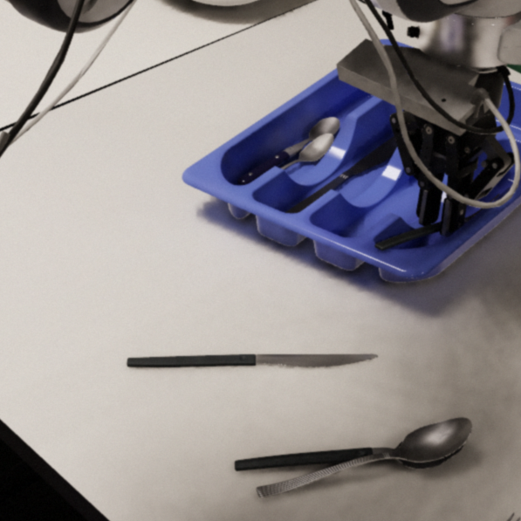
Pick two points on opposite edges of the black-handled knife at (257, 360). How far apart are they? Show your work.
Actual size ~ 21.1 cm
Endpoints: (126, 361), (369, 360)
Size in pixels = sqrt((369 - 126)**2 + (361 - 360)**2) = 243 px
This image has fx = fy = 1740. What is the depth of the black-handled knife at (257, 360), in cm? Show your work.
Distance = focal length * actual size / size in pixels = 1740 * 21.1 / 243 = 151.1 cm
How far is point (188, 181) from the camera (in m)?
1.674
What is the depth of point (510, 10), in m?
1.479
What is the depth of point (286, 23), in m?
2.010
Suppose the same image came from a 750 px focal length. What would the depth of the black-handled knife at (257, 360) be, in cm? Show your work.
Distance = focal length * actual size / size in pixels = 750 * 21.1 / 243 = 65.1 cm
